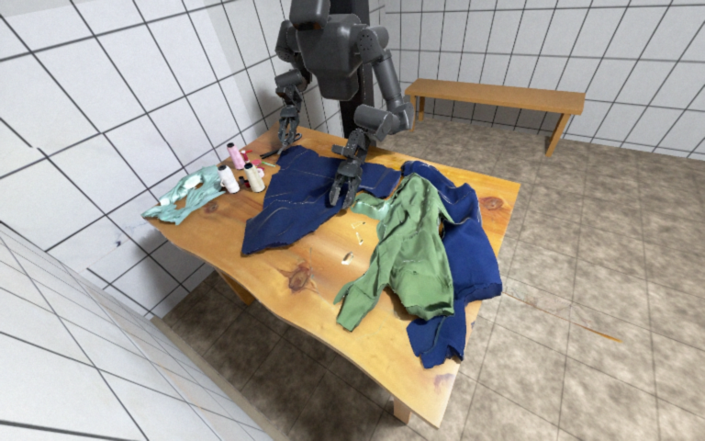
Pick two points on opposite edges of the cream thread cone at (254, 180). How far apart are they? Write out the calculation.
Real span ~ 13.1 cm
Opposite edges: (246, 163), (260, 191)
Span in the image = sqrt((260 - 246)**2 + (191 - 163)**2) = 31 px
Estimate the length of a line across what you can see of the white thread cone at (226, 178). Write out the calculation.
Real span ~ 12.9 cm
Opposite edges: (220, 166), (234, 193)
Span in the image = sqrt((234 - 220)**2 + (193 - 166)**2) = 30 px
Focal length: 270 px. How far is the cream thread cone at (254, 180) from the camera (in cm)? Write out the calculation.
Depth = focal length * real span / span in the image = 270 * 13.1 / 31 = 114.1 cm
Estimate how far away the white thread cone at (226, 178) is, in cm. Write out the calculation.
Depth = focal length * real span / span in the image = 270 * 12.9 / 30 = 116.1 cm
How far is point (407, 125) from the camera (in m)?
1.084
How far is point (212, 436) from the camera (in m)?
0.663
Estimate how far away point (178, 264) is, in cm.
171.8
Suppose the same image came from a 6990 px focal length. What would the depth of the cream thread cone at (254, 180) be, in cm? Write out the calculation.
Depth = focal length * real span / span in the image = 6990 * 13.1 / 31 = 2953.8 cm
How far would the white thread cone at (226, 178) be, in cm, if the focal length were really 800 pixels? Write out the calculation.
Depth = focal length * real span / span in the image = 800 * 12.9 / 30 = 344.0 cm
